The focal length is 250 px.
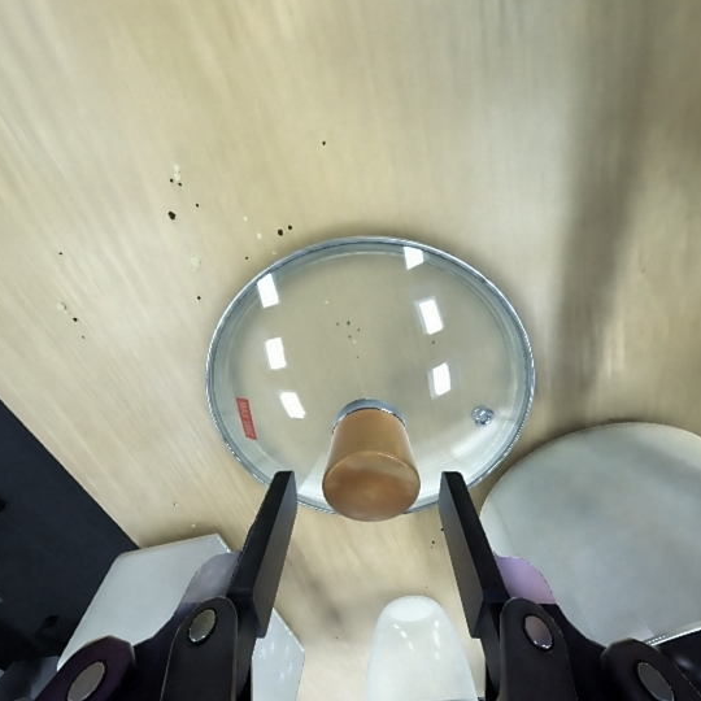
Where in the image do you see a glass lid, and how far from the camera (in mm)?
(410, 401), 112 mm

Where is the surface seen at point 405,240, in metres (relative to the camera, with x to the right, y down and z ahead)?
(0.024, -0.045, 0.097)

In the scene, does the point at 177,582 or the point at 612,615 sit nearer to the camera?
the point at 612,615

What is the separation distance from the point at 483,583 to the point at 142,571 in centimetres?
23.1

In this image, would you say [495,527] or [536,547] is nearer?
[536,547]

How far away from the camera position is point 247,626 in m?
0.068

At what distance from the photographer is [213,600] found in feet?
0.212

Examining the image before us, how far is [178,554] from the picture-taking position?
19.1 centimetres

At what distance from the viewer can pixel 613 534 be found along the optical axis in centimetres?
10.1

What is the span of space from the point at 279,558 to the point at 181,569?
5.88 inches

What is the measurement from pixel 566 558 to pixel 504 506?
0.038 meters

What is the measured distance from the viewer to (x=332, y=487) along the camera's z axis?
0.091 m

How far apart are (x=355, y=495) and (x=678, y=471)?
14.7 cm

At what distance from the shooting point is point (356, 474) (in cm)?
8.8

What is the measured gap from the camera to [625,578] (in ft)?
0.302

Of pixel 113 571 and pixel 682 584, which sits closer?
pixel 682 584

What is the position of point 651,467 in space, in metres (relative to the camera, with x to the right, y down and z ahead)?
(0.143, 0.054, 0.109)

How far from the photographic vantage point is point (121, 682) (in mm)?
56
